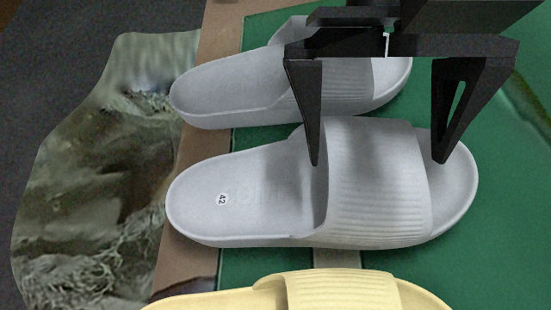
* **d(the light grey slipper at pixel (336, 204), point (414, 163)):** 6.8 centimetres
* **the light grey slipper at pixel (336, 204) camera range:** 23.0 centimetres
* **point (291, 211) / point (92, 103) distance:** 54.6 centimetres
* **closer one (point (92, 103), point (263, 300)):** Point (263, 300)
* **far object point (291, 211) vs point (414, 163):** Point (291, 211)
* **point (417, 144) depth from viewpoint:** 25.7 centimetres
